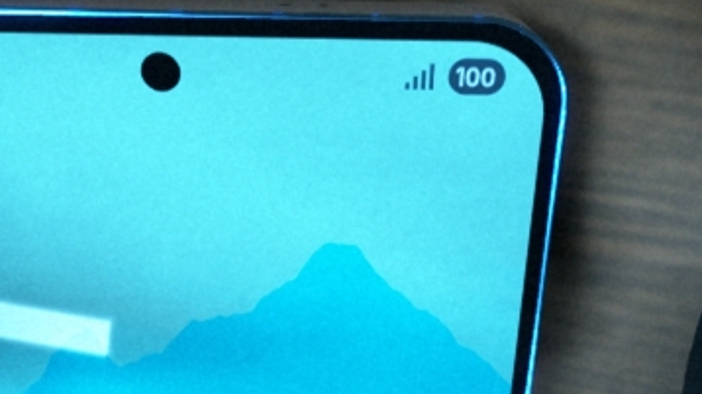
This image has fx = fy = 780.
Operator: Tell me the distance from the camera to the spot at pixel 571,373. (in mm)
Robot: 88
Operator: Can you tell how far the spot at pixel 48,0 is from the camera (mm)?
Robot: 67
Operator: Quick one: depth of the spot at pixel 491,298 (mm)?
Robot: 75
Operator: How far is the spot at pixel 571,373 away from the spot at pixel 195,295 (mm)?
Robot: 44
Operator: At what distance from the camera does the spot at pixel 195,295 appear (mm)?
Robot: 75
Operator: How far back from the lens is the spot at pixel 155,275 (mm)?
Robot: 74
Operator: How much is the distance from the spot at pixel 48,0 to the spot at pixel 218,34 (mm)?
Robot: 16
Operator: In this picture, how far from the camera is the spot at pixel 218,34 (mm)?
Robot: 65
